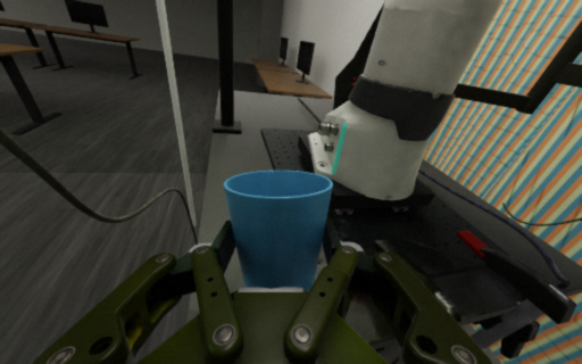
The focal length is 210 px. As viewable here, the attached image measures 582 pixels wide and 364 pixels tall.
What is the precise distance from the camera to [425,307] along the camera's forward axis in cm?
8.2

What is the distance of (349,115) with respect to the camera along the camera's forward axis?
291 mm

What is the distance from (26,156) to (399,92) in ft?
0.943

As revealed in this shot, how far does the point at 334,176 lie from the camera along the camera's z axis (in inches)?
12.38

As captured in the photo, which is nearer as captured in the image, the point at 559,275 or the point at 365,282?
the point at 365,282

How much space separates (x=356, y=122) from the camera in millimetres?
276

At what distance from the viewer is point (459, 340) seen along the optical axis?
70 mm

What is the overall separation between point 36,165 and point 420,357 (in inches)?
6.74

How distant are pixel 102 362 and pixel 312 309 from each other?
6.7 cm

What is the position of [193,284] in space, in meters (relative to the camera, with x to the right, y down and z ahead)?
(-0.052, 0.055, 0.114)

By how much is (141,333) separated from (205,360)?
0.159 feet

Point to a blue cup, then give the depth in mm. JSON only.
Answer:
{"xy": [289, 240], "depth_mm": 127}

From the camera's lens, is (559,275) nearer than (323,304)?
No

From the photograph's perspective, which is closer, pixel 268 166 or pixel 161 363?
pixel 161 363

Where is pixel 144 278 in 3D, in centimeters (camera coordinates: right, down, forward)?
(-6.7, 4.4, 9.7)

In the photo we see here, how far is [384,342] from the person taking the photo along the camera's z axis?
207 millimetres

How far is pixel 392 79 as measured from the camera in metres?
0.235

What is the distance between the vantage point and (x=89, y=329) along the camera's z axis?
7.4 cm
